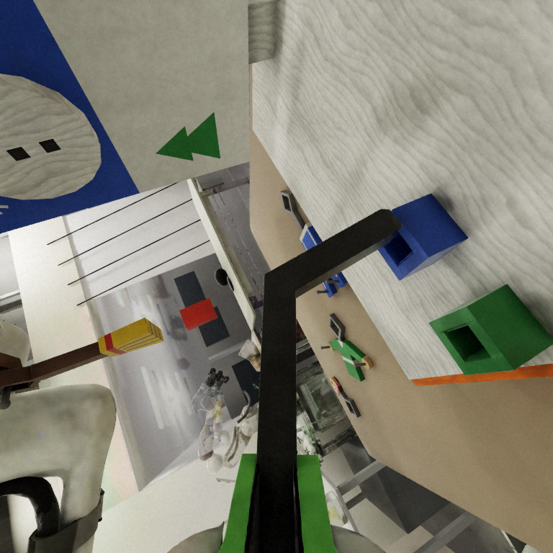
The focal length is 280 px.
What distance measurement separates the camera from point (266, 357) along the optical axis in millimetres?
99

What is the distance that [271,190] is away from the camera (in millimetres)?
502

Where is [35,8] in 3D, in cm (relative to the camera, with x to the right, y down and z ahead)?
(-11.7, -13.0, 13.8)

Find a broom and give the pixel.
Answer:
(17,377)

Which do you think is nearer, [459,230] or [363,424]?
[459,230]

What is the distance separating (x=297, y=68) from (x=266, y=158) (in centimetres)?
27.4

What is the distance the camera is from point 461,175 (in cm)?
12.2

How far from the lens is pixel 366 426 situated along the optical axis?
21.11 inches

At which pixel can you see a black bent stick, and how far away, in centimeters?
[275,425], 9.1 centimeters

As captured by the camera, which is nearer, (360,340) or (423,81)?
(423,81)

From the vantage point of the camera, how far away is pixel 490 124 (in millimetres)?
105

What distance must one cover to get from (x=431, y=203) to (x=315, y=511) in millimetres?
132

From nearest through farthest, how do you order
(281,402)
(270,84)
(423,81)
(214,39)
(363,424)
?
(281,402), (423,81), (214,39), (270,84), (363,424)

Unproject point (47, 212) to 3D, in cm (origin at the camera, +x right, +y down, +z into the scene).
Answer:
(-19.2, -5.3, 23.8)

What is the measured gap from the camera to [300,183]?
26.7 centimetres

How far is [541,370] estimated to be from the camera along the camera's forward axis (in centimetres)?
12.5

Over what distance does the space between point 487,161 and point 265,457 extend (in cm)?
13.4

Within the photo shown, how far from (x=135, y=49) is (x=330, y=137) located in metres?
0.13

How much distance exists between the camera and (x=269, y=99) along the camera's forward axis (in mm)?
257
